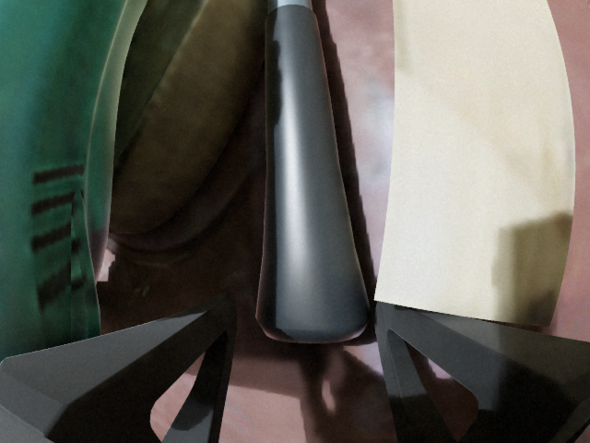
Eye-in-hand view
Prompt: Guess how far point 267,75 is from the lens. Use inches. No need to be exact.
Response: 4

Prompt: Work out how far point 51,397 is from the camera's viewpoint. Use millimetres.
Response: 18

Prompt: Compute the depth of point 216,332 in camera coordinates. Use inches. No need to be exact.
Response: 3

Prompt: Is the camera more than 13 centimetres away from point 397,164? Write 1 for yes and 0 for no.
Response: 0

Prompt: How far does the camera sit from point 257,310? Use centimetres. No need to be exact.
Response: 9

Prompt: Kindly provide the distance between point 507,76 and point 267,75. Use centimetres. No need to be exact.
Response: 8

